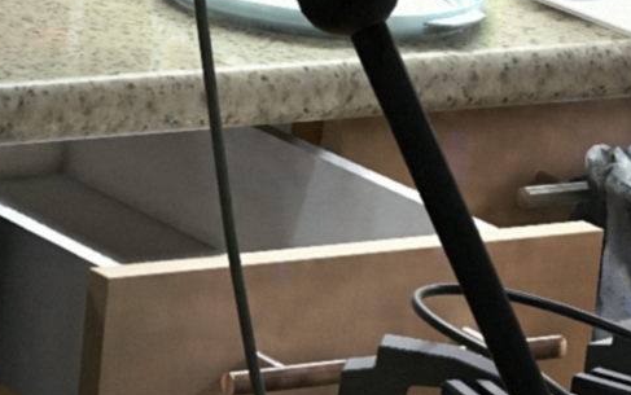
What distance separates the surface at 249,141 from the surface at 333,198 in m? ~0.08 meters
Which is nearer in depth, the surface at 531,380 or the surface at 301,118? It looks like the surface at 531,380 is nearer.
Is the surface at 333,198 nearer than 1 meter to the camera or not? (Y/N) N
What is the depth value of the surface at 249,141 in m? About 2.89 meters from the camera.
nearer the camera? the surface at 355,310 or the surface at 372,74 That would be the surface at 372,74.
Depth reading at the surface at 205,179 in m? I'd estimate 2.93 meters.
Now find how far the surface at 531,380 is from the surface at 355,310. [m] Approximately 0.53 meters.
